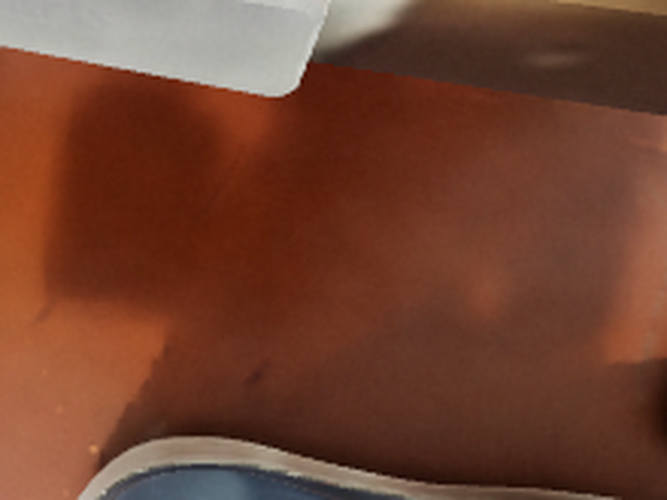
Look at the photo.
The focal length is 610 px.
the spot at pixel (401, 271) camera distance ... 0.26 meters
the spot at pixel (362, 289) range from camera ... 0.25 meters
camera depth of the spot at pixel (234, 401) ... 0.23 meters
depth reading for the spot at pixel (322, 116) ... 0.26 meters
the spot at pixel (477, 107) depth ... 0.27 meters
